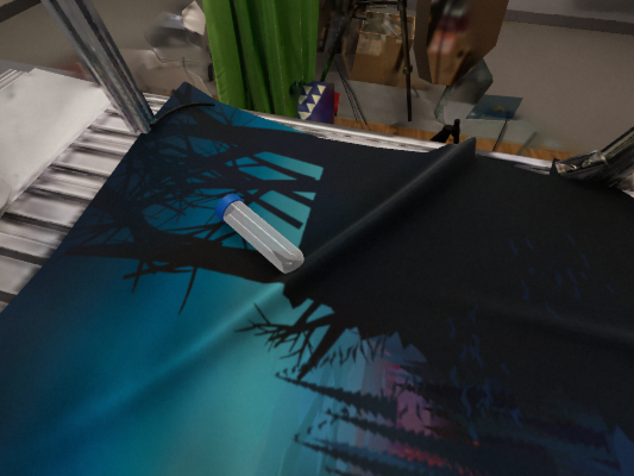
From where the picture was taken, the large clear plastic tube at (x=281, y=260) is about 22.8 centimeters away.
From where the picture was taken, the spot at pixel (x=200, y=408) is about 18.4 centimeters away.
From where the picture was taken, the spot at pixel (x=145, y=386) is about 17.8 centimeters away.
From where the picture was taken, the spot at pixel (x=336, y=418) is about 19.3 centimeters away.
